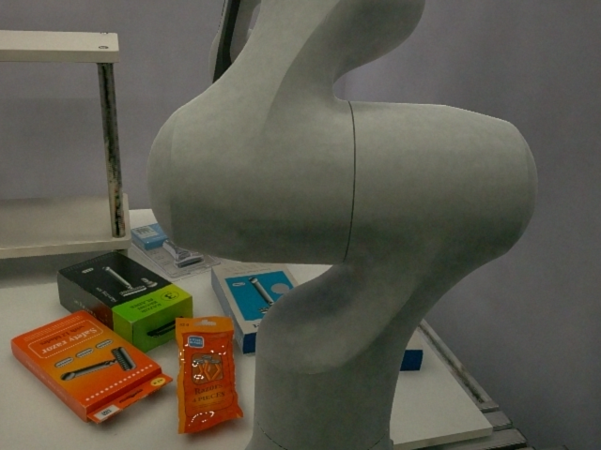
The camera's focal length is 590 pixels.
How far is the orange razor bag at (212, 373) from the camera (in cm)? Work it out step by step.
Real size ≈ 6.9 cm
Opposite edges: (177, 376), (235, 372)
Apparent size = √((235 − 177)² + (376 − 372)²) = 58 px
Distance = focal length × real size ÷ apparent size = 590 × 6.9 ÷ 58 = 70.2 cm
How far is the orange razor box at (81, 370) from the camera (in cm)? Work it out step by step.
Real size ≈ 10.8 cm
Opposite edges: (57, 397), (116, 333)
Apparent size = √((116 − 57)² + (397 − 333)²) = 87 px
Distance = focal length × real size ÷ apparent size = 590 × 10.8 ÷ 87 = 73.2 cm
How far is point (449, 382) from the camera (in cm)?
74.3
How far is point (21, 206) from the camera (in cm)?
100.4
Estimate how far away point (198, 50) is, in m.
1.110
